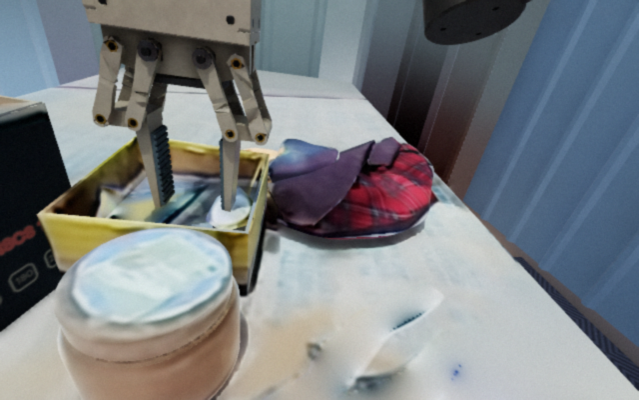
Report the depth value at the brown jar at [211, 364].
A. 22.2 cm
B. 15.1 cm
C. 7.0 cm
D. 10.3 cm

B. 15.1 cm

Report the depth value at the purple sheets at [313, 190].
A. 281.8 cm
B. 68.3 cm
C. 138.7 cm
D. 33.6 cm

D. 33.6 cm

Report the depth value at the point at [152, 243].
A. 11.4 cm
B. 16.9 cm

B. 16.9 cm

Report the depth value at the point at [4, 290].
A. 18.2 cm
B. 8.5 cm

A. 18.2 cm

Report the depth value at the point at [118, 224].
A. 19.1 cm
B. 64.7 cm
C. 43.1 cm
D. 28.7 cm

A. 19.1 cm

